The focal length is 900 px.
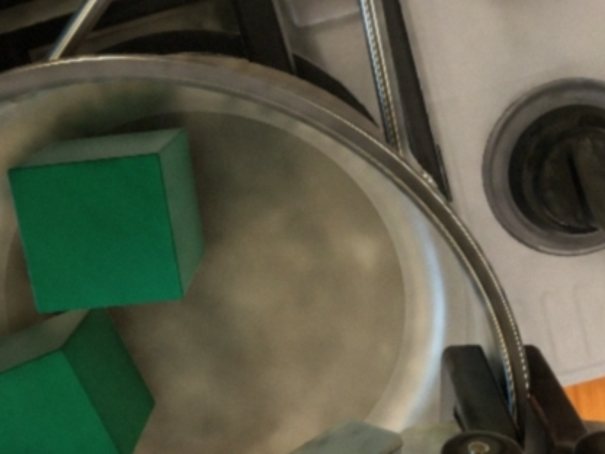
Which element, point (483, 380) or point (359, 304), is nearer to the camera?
point (483, 380)

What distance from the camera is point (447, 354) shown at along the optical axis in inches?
6.39

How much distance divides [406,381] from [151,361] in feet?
0.20

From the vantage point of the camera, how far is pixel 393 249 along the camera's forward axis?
20.3cm

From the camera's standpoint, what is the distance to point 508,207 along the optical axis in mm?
249

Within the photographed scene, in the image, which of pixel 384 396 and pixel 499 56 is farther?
pixel 499 56

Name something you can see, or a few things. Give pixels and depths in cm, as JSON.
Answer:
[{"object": "stove knob", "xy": [575, 195], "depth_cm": 23.3}, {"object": "green cube", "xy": [134, 239], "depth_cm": 17.3}]

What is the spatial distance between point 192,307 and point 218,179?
31 millimetres

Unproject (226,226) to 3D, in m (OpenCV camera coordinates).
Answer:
(-0.017, 0.000, 0.204)

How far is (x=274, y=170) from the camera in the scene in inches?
7.86

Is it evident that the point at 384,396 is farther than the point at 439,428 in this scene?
Yes

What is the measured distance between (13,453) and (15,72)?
8.9 cm

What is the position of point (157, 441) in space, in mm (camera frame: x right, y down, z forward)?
(-35, 52, 220)

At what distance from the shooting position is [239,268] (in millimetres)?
206

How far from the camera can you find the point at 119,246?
17.3cm

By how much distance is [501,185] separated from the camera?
248 millimetres

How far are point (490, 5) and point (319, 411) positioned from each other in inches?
4.56

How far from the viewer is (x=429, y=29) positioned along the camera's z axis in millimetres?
241
